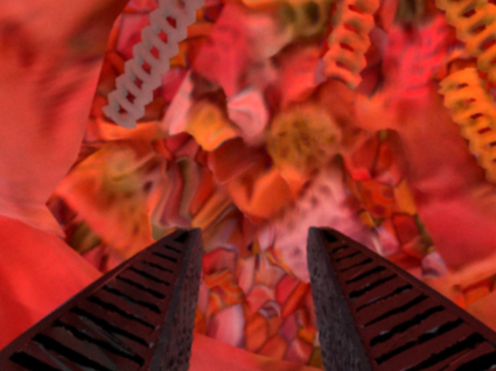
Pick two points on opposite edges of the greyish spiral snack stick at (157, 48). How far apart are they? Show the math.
Actual size ≈ 1.2 cm
Edges: (141, 40), (173, 57)
Size in the image = √((173 - 141)² + (57 - 40)²) = 36 px
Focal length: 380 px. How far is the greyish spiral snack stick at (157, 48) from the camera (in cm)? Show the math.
Depth = focal length × actual size / size in the image = 380 × 1.2 / 36 = 12.7 cm
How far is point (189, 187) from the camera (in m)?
0.148
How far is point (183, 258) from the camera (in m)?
0.076
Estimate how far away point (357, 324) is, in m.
0.061
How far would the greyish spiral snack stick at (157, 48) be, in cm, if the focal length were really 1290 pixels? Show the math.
Depth = focal length × actual size / size in the image = 1290 × 1.2 / 36 = 43.0 cm
